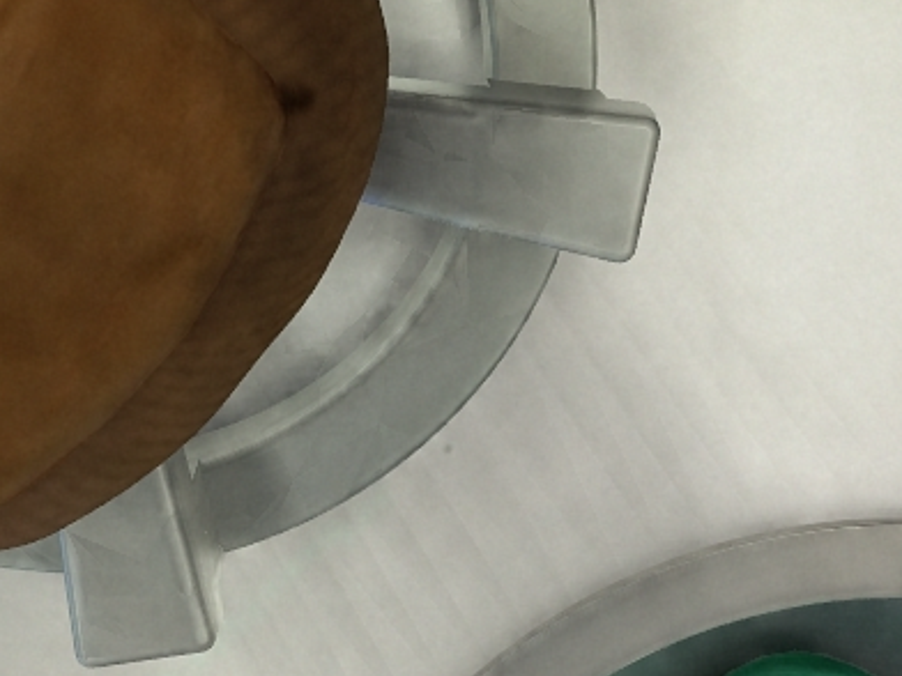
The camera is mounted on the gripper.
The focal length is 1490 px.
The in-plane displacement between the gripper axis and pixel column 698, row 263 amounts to 44 mm to the right and 1 mm up.
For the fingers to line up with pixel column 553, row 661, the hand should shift 26 mm to the right.
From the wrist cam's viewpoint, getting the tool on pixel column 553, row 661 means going down.
